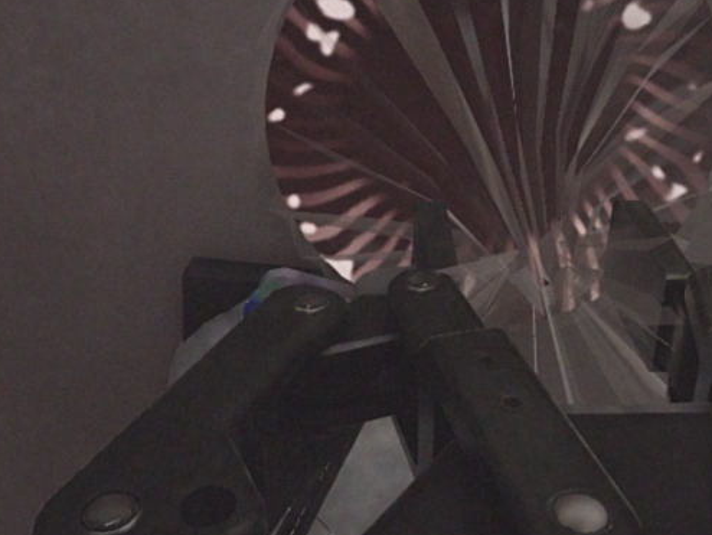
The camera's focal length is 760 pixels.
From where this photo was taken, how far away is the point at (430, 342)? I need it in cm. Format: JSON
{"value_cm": 10.3}
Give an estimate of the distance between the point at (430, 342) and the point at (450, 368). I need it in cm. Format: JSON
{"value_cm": 0.7}
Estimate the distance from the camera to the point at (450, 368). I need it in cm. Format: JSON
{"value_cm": 9.6}
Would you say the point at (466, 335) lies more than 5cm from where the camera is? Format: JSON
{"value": true}
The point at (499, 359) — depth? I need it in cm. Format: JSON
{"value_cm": 9.7}
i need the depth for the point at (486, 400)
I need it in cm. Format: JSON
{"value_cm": 9.0}
